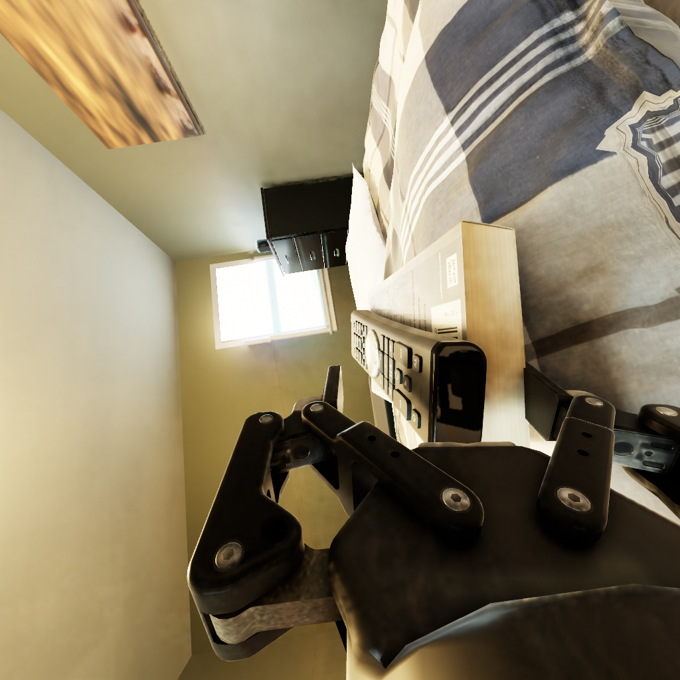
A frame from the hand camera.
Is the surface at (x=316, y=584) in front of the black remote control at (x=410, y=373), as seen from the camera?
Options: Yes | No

Yes

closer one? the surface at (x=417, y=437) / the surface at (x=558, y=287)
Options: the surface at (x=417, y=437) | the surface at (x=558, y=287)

the surface at (x=558, y=287)

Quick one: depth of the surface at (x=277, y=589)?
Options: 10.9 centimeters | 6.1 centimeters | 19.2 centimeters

6.1 centimeters

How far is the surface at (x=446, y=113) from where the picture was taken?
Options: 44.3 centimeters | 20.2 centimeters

20.2 centimeters

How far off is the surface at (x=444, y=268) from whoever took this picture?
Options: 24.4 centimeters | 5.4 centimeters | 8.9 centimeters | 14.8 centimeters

14.8 centimeters

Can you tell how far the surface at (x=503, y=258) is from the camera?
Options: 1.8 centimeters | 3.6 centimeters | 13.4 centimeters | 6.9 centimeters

13.4 centimeters

